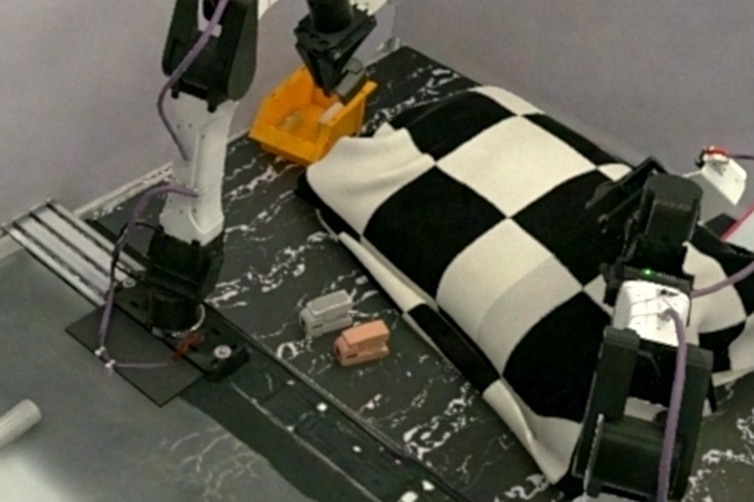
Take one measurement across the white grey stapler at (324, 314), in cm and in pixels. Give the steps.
Actual size ≈ 7.1 cm
Endpoints: (299, 323), (352, 305)
Size in pixels = √((352 - 299)² + (323 - 305)²) = 56 px
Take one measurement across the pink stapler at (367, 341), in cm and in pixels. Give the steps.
Actual size ≈ 7.0 cm
Endpoints: (334, 350), (388, 336)
Size in pixels = √((388 - 334)² + (350 - 336)²) = 56 px
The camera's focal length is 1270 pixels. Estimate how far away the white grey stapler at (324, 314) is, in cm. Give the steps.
Distance from the camera = focal length × actual size / size in pixels = 1270 × 7.1 / 56 = 161.0 cm
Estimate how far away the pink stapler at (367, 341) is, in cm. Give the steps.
Distance from the camera = focal length × actual size / size in pixels = 1270 × 7.0 / 56 = 158.8 cm
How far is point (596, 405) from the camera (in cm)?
104.9
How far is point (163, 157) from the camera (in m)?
1.986
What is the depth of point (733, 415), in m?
1.610
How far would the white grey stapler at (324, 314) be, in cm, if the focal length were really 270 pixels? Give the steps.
Distance from the camera = focal length × actual size / size in pixels = 270 × 7.1 / 56 = 34.2 cm
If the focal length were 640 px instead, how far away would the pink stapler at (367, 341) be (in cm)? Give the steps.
Distance from the camera = focal length × actual size / size in pixels = 640 × 7.0 / 56 = 80.0 cm
